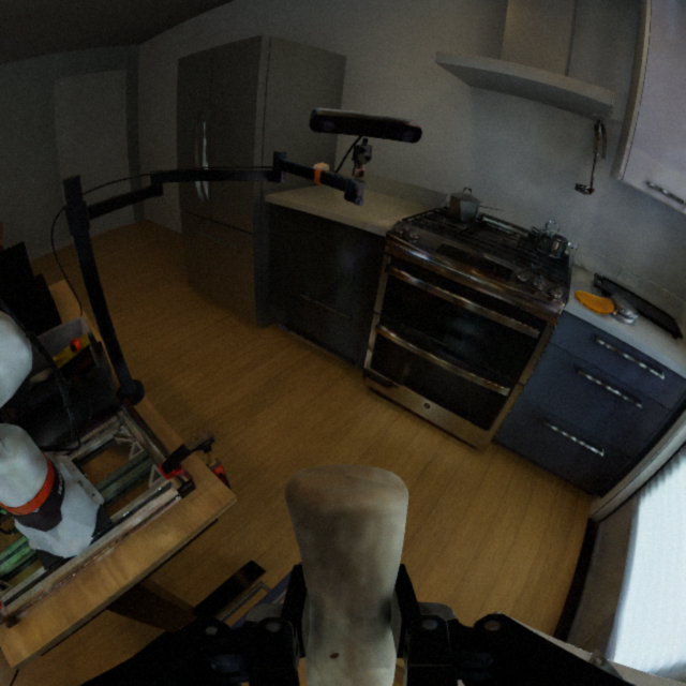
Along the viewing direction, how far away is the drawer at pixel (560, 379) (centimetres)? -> approximately 121 cm
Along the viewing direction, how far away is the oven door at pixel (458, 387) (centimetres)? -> approximately 146 cm
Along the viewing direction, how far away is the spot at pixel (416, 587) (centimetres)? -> approximately 105 cm
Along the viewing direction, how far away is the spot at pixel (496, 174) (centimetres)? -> approximately 153 cm
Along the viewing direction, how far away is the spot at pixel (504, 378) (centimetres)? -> approximately 130 cm
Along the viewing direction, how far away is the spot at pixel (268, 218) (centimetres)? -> approximately 183 cm
